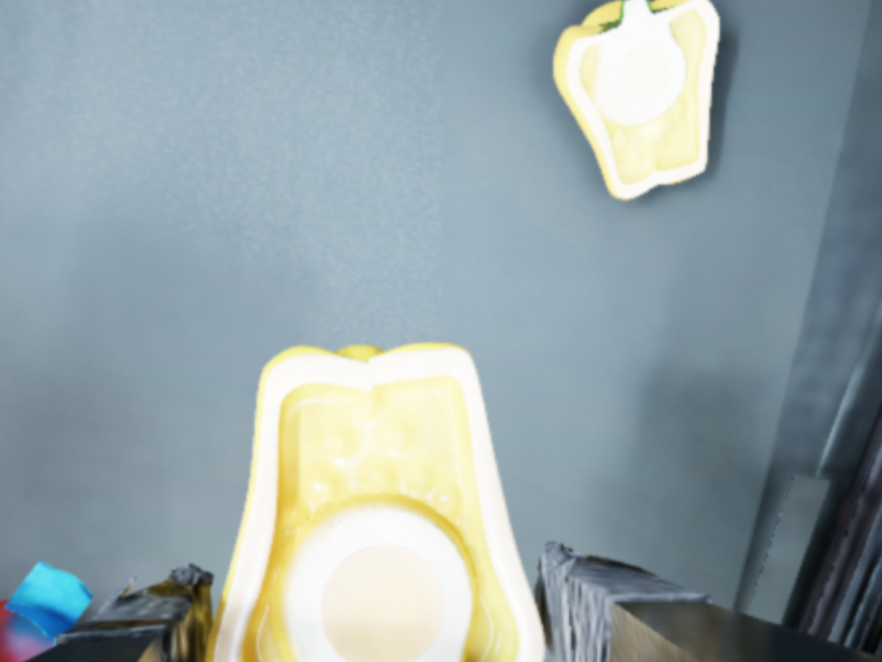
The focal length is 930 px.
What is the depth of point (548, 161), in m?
0.309
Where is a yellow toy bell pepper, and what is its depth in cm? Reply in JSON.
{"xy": [670, 49], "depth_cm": 27.8}
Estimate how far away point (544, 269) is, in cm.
31.8
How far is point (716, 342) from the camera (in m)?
0.326
